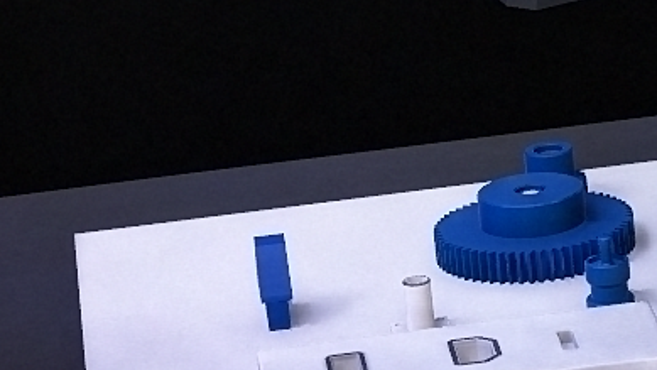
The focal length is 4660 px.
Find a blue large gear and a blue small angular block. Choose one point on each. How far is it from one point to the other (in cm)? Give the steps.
Blue large gear: at (495, 249), depth ≈ 142.7 cm
Blue small angular block: at (269, 288), depth ≈ 140.0 cm
Gap in the image plane ≈ 6.9 cm
Depth gap = 142.7 - 140.0 = 2.7 cm
Straight-line distance = √(gap in the image plane² + depth gap²) = √(6.9² + 2.7²) = 7.4 cm
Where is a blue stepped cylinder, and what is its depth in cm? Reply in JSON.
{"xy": [613, 289], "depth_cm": 138.8}
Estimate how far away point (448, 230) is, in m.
1.449
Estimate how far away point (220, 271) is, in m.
1.465
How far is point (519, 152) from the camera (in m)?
1.577
